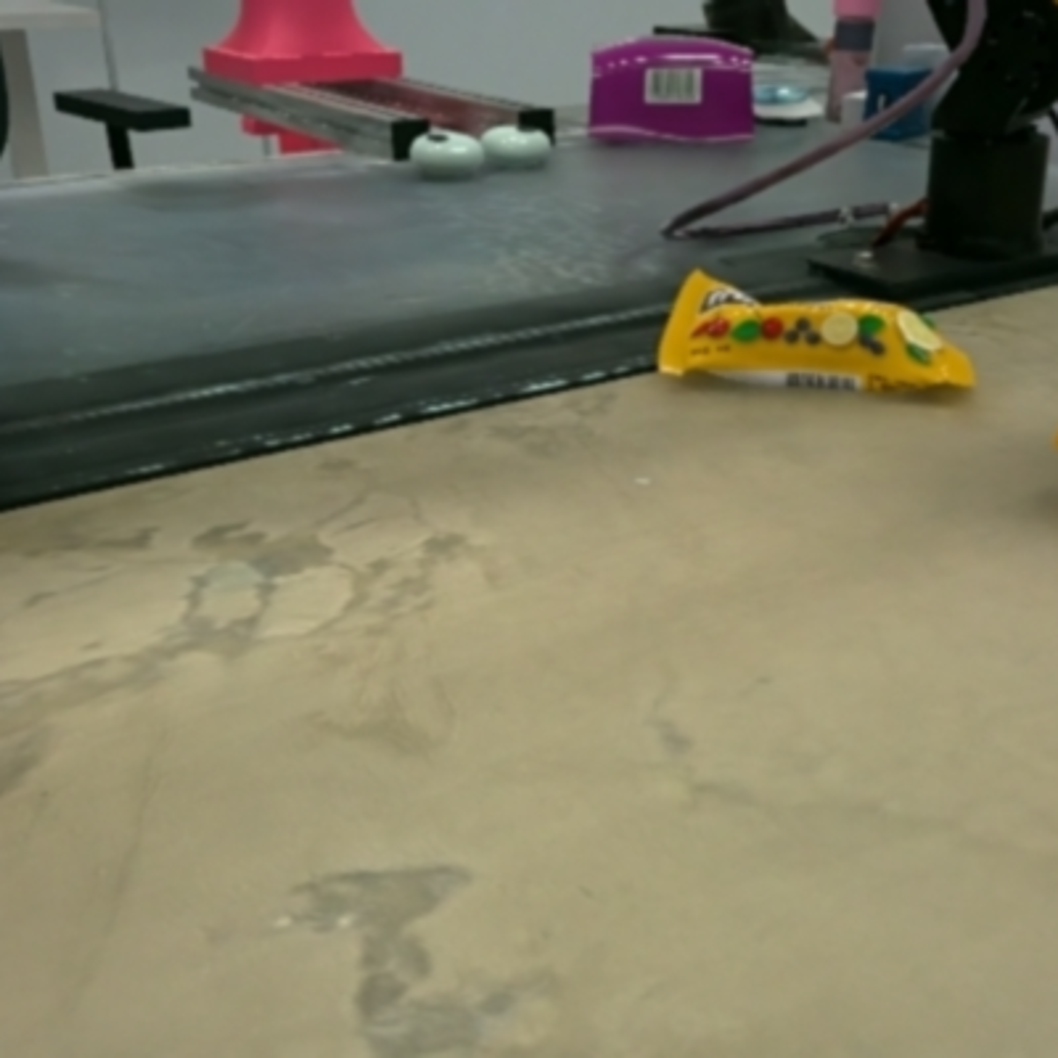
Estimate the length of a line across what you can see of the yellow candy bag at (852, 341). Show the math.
True size ≈ 12.1 cm
Opposite edges: (669, 320), (965, 355)
Size in pixels = sqrt((965 - 669)^2 + (355 - 320)^2) = 298 px
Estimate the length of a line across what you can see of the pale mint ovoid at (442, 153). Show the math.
True size ≈ 5.0 cm
Opposite edges: (410, 153), (484, 153)
Size in pixels = 484 - 410 = 74 px
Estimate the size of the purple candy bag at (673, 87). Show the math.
True size ≈ 12.8 cm
Opposite edges: (590, 87), (751, 87)
Size in pixels = 751 - 590 = 161 px
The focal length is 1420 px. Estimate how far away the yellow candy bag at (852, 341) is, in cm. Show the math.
Depth = focal length * true size / size in pixels = 1420 * 12.1 / 298 = 57.7 cm
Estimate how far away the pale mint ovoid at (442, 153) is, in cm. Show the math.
Depth = focal length * true size / size in pixels = 1420 * 5.0 / 74 = 95.9 cm
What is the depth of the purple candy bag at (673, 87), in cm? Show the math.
Depth = focal length * true size / size in pixels = 1420 * 12.8 / 161 = 112.9 cm
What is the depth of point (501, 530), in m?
0.444
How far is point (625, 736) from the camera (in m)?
0.335
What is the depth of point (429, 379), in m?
0.579
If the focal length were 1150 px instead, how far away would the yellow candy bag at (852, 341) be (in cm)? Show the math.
Depth = focal length * true size / size in pixels = 1150 * 12.1 / 298 = 46.7 cm
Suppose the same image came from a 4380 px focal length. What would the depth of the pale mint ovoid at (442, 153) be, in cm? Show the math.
Depth = focal length * true size / size in pixels = 4380 * 5.0 / 74 = 295.9 cm
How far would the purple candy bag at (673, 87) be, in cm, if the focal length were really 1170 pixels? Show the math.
Depth = focal length * true size / size in pixels = 1170 * 12.8 / 161 = 93.0 cm
